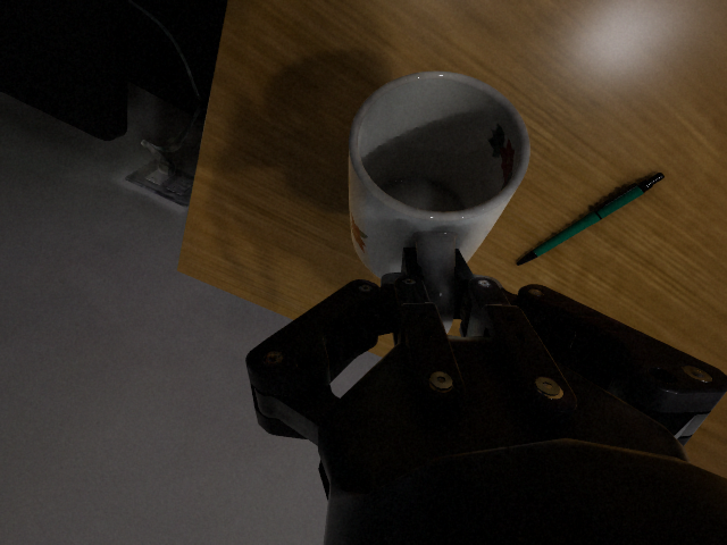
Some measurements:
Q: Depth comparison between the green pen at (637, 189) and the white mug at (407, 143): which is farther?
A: The green pen
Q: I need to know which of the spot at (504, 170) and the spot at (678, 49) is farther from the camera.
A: The spot at (678, 49)
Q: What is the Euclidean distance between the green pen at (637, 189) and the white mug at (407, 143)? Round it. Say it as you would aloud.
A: Nine inches
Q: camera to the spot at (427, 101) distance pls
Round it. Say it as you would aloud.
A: Seven inches
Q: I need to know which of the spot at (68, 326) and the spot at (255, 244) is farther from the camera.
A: The spot at (68, 326)
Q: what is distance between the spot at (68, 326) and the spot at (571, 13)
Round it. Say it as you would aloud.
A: Twenty-six inches
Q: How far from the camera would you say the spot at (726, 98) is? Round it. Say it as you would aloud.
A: Nine inches
